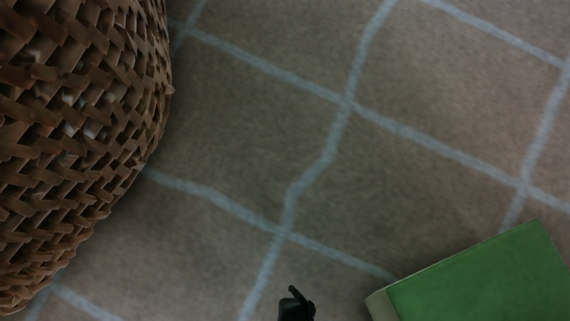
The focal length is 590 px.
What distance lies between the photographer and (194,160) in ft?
0.519

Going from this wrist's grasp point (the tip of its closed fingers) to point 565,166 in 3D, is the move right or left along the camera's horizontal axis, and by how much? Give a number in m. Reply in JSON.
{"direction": "right", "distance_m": 0.030}

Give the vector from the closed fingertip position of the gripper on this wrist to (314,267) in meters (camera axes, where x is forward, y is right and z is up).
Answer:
(0.030, -0.036, 0.007)

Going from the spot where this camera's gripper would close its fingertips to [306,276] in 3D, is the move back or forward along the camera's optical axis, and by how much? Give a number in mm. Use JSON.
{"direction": "forward", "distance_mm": 30}

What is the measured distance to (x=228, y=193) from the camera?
15.5 centimetres

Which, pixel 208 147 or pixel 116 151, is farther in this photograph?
pixel 208 147

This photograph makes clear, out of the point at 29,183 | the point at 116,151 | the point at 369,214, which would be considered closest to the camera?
the point at 29,183

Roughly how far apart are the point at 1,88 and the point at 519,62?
134 mm

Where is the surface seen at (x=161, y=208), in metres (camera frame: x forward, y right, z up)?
(0.154, -0.032, -0.013)

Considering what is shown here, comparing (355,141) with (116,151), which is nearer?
(116,151)

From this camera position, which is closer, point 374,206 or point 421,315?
point 421,315

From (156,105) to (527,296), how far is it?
9.4 cm

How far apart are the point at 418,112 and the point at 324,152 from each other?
0.028 m

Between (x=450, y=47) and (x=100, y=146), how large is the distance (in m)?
0.101

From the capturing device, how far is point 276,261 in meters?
0.150

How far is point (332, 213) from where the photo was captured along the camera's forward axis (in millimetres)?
153

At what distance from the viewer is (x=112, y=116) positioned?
120 millimetres

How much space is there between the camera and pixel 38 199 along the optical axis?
0.367 feet

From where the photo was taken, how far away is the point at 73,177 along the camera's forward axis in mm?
116

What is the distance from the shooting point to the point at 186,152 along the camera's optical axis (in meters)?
0.159

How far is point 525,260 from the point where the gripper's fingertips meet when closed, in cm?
1.6

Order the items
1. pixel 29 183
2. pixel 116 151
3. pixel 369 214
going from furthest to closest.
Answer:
pixel 369 214 → pixel 116 151 → pixel 29 183

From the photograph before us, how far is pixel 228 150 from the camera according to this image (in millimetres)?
159

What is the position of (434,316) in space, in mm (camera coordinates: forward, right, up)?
(112, 28, -30)

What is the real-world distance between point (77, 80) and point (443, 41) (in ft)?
0.350

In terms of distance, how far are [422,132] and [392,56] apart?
24 millimetres

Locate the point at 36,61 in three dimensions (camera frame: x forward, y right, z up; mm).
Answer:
(88, -37, 15)
